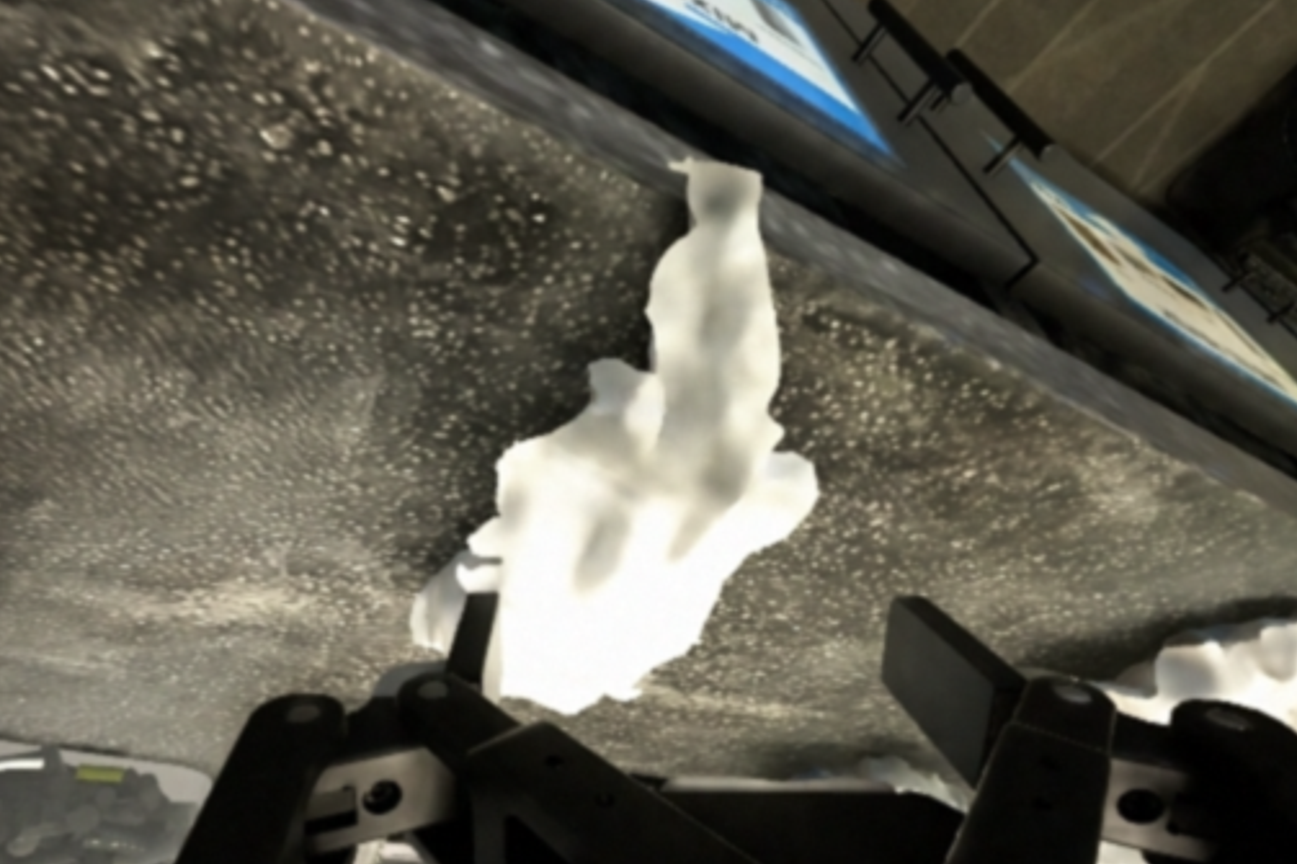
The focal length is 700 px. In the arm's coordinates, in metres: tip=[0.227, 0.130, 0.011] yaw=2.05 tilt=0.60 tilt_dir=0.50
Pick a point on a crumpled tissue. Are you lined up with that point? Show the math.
Crumpled tissue: pixel (596, 548)
Where the gripper would land if lowered vertically: (676, 570)
Error right in the picture ~ -0.020 m
Error up in the picture ~ 0.006 m
Picture right, in the arm's axes = (cos(yaw), sin(yaw)) = (cos(2.05), sin(2.05)) = (-0.461, 0.887)
Picture up, in the arm's axes = (-sin(yaw), cos(yaw)) = (-0.887, -0.461)
Move = error right * picture right + error up * picture up = -0.020 * (-0.461, 0.887) + 0.006 * (-0.887, -0.461) = (0.004, -0.021) m
New position = tip + move = (0.227, 0.130) + (0.004, -0.021) = (0.231, 0.109) m
Distance to move = sqrt(0.004**2 + (-0.021)**2) = 0.021 m
Lined up (within 0.02 m)? 0.021 >= 0.02, so no
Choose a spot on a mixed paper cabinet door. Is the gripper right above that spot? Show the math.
Mixed paper cabinet door: pixel (710, 42)
Where the gripper would land if lowered vertically: (676, 570)
Error right in the picture ~ 0.039 m
Error up in the picture ~ 0.041 m
Picture right, in the arm's axes = (cos(yaw), sin(yaw)) = (cos(2.05), sin(2.05)) = (-0.461, 0.887)
Picture up, in the arm's axes = (-sin(yaw), cos(yaw)) = (-0.887, -0.461)
Move = error right * picture right + error up * picture up = 0.039 * (-0.461, 0.887) + 0.041 * (-0.887, -0.461) = (-0.054, 0.016) m
New position = tip + move = (0.227, 0.130) + (-0.054, 0.016) = (0.173, 0.146) m
Distance to move = sqrt((-0.054)**2 + 0.016**2) = 0.056 m
Lined up (within 0.02 m)? 0.056 >= 0.02, so no
